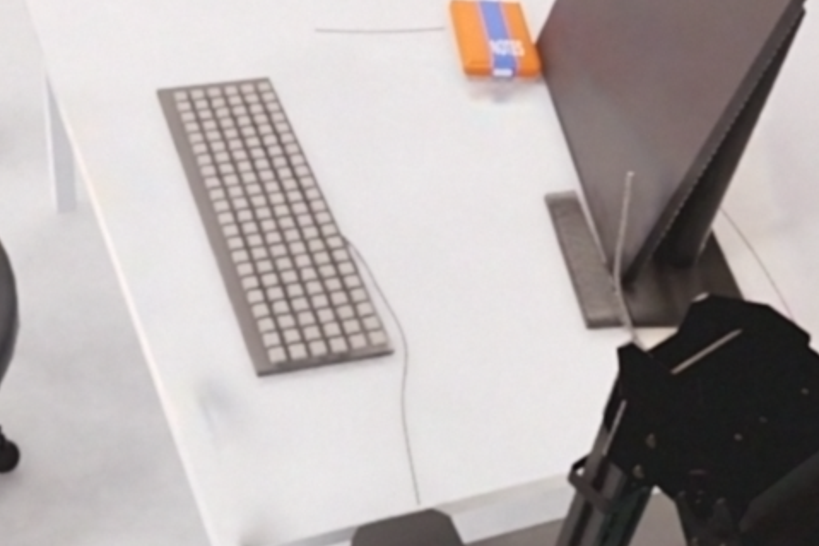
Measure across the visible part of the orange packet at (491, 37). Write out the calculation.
Physical span: about 9.4 cm
Edges: (454, 37), (531, 37)
Span in the image = 531 - 454 = 77 px
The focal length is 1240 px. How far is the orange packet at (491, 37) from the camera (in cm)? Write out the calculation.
Distance from the camera = focal length * physical span / span in the image = 1240 * 9.4 / 77 = 151.4 cm
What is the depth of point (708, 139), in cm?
111.6
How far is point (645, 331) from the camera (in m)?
1.206
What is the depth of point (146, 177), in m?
1.312
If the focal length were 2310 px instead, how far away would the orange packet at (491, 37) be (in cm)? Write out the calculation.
Distance from the camera = focal length * physical span / span in the image = 2310 * 9.4 / 77 = 282.0 cm
